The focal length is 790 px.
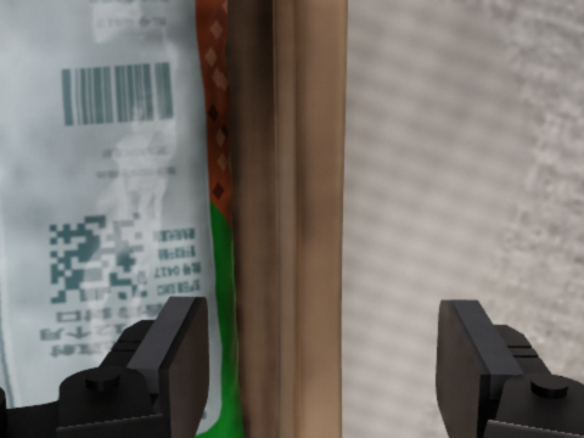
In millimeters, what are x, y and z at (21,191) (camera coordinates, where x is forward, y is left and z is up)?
(214, 74, 7)

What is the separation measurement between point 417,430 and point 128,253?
11.7cm

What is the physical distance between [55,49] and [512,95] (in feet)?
0.438

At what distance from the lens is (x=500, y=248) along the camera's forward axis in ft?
0.817

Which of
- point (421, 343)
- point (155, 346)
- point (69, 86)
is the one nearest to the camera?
point (155, 346)

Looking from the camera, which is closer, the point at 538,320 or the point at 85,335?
the point at 85,335

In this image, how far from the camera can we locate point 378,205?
9.73 inches

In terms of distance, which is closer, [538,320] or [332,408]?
[332,408]

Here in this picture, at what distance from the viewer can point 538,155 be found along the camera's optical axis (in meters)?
0.242

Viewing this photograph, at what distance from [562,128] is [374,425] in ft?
0.374

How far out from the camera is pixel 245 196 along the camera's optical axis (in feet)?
0.801

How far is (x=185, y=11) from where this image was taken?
217mm

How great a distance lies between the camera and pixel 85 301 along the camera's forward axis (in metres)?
0.215

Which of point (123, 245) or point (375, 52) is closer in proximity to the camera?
point (123, 245)

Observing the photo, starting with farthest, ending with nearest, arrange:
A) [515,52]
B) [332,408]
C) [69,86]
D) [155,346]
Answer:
[515,52], [69,86], [332,408], [155,346]

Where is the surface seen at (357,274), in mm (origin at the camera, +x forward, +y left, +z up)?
(252, -21, -18)

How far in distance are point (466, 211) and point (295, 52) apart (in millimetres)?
125

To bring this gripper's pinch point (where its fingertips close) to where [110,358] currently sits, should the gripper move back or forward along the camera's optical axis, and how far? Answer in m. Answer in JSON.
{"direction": "back", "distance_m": 0.019}

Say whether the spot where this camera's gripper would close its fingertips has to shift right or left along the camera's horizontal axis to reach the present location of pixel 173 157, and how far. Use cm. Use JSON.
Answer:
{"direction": "left", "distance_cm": 3.8}

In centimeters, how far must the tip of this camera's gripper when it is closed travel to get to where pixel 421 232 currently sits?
10.5

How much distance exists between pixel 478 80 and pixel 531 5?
0.026 meters

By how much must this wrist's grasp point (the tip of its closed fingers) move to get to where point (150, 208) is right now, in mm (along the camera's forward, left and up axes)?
(63, 45, 29)

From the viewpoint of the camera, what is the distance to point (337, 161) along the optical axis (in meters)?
0.139

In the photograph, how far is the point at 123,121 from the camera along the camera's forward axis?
21.2 centimetres

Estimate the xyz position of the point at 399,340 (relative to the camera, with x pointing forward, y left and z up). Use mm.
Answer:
(257, -35, -40)

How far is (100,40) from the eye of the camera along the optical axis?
0.213 m

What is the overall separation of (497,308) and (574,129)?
0.200ft
